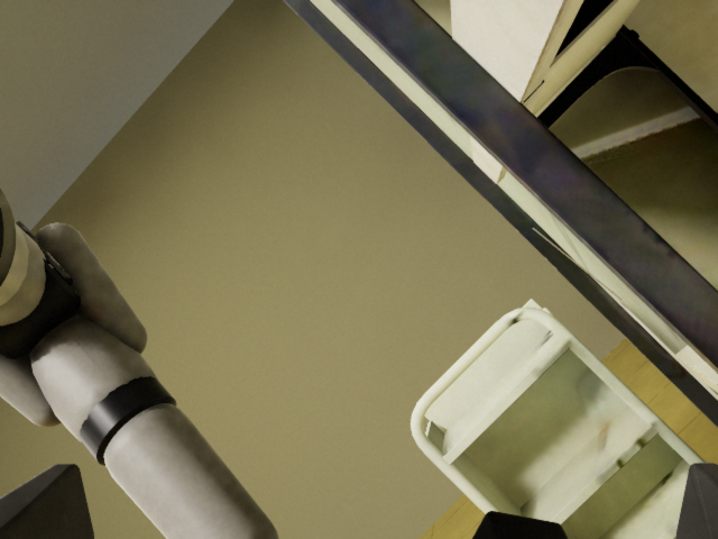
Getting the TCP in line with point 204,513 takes 10 cm left and 30 cm down.
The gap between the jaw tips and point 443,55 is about 38 cm.
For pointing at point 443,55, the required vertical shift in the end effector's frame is down.
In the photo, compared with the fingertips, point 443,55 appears higher.
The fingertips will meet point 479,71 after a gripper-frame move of 5 cm right, 4 cm down and 37 cm forward.
